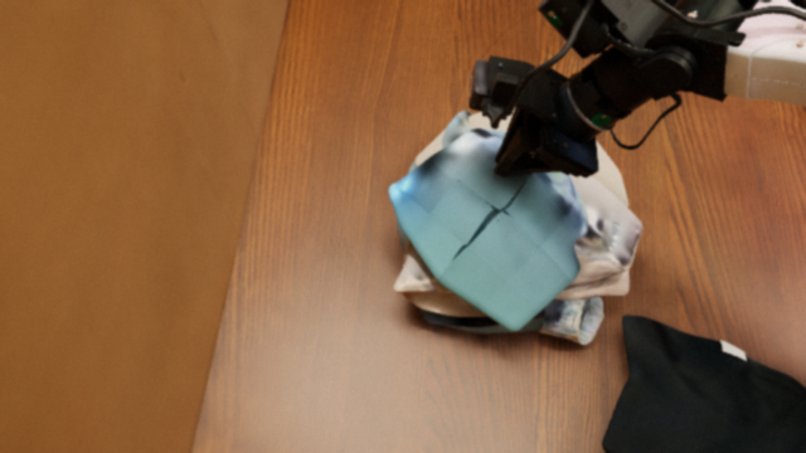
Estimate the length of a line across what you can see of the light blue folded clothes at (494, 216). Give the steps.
True size ≈ 19.7 cm
Edges: (444, 147), (554, 298)
Apparent size = √((554 - 444)² + (298 - 147)²) = 187 px
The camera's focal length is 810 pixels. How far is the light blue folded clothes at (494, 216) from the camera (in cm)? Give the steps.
Depth = focal length · true size / apparent size = 810 · 19.7 / 187 = 85.3 cm
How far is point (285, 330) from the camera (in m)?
0.952
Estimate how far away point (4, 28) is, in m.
0.539
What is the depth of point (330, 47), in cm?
117.3
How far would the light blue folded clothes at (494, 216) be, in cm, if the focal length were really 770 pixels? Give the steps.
Depth = focal length · true size / apparent size = 770 · 19.7 / 187 = 81.1 cm
